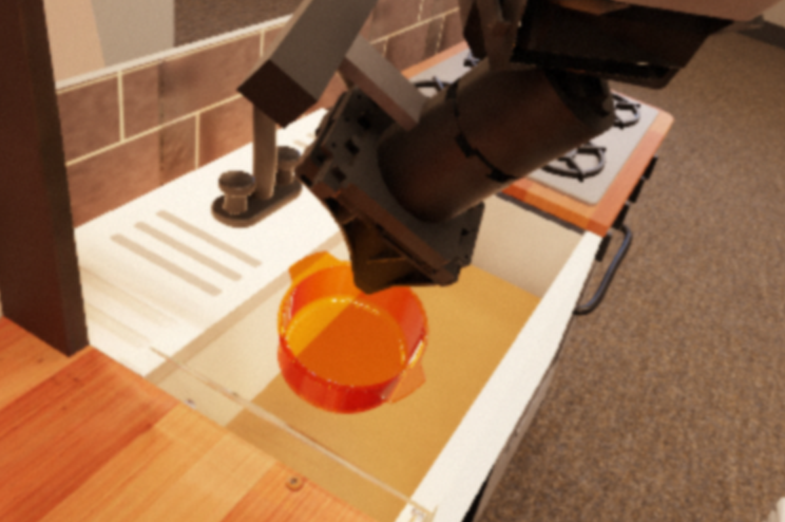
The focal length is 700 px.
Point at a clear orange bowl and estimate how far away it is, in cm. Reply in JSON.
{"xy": [356, 357], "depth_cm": 42.2}
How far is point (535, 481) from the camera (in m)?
0.99
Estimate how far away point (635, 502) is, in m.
1.00
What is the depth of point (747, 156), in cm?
218.8
